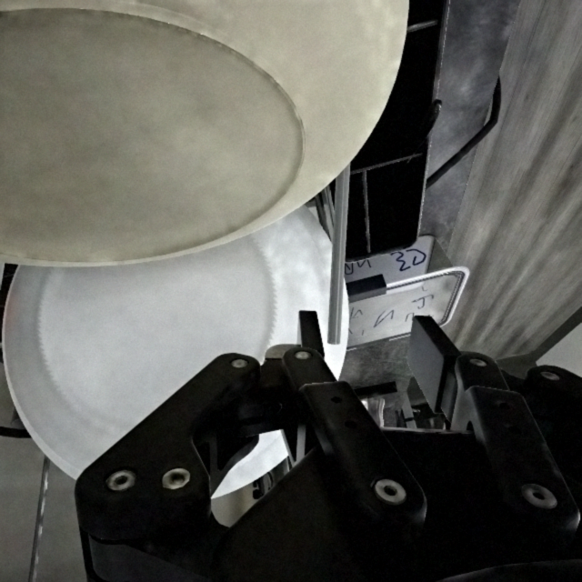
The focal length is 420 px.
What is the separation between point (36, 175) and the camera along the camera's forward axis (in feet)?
0.430

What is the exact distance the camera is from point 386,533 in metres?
0.066

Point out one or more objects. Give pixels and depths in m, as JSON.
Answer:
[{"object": "thin grey straw", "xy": [336, 265], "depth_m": 0.244}]

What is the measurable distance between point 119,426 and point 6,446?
36.9 cm

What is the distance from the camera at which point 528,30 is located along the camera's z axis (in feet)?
4.243

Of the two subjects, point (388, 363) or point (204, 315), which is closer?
point (204, 315)

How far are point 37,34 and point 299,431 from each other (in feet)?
0.351

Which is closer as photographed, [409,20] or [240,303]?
[409,20]

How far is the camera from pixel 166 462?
3.16 inches

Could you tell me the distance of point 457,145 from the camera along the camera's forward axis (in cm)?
45.5

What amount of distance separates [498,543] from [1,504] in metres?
0.580

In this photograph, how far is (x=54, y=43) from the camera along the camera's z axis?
0.091 meters

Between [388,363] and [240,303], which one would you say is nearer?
[240,303]

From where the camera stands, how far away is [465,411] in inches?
4.20

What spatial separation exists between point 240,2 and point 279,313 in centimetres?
17.3

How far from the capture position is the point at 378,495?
0.227 ft

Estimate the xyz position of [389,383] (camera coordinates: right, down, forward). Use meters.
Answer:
(0.313, 0.292, 1.327)

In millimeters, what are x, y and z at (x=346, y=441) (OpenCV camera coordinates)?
(11, 29, 81)
